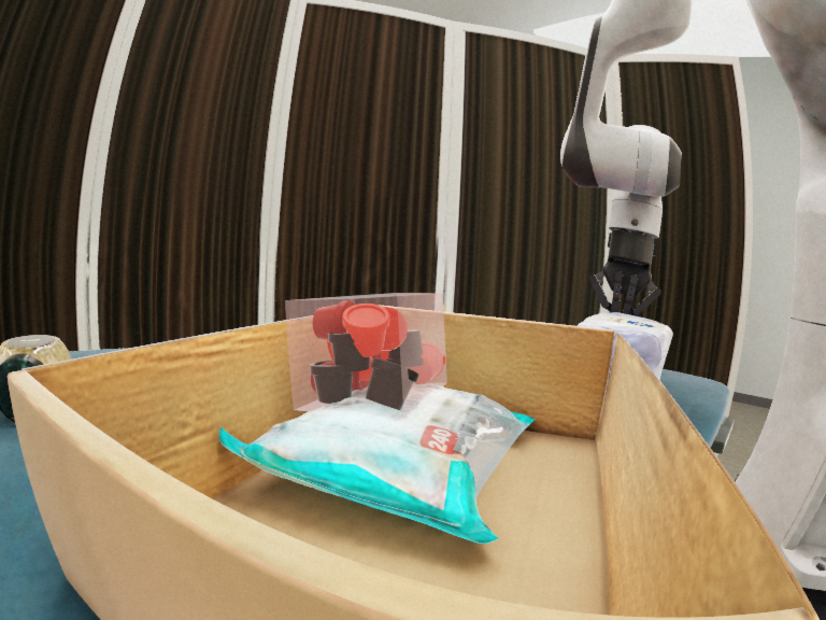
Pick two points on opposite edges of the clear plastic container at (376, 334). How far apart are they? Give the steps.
True size ≈ 7.6 cm
Edge pixels: (363, 295), (370, 413)
Size in the image = √((370 − 363)² + (413 − 295)²) = 118 px
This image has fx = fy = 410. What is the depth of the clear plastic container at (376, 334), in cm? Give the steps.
Depth = focal length × true size / size in the image = 410 × 7.6 / 118 = 26.4 cm
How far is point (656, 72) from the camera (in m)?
1.12
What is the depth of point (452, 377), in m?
0.42
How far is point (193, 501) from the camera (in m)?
0.07
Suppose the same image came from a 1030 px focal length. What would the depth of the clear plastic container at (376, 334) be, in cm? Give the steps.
Depth = focal length × true size / size in the image = 1030 × 7.6 / 118 = 66.3 cm
